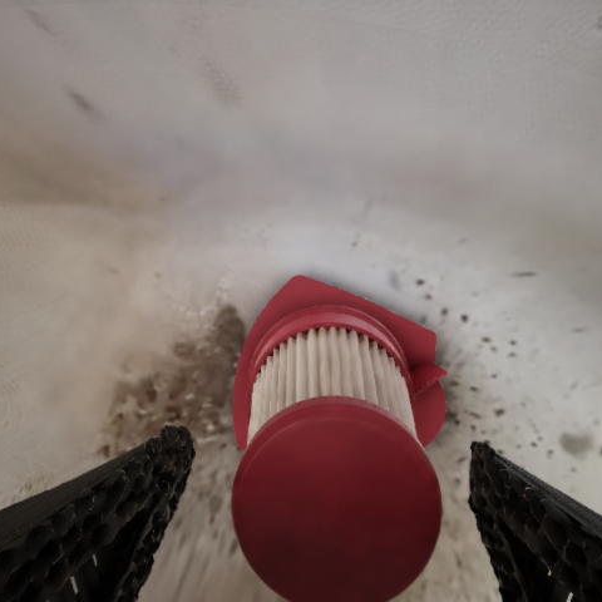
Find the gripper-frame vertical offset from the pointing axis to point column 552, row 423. Down 39 mm.
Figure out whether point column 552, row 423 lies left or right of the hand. Right.
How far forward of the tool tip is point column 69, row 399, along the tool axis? 55 mm.
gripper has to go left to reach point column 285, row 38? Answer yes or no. Yes.
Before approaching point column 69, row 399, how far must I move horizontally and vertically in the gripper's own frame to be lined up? Left 143 mm and down 26 mm.
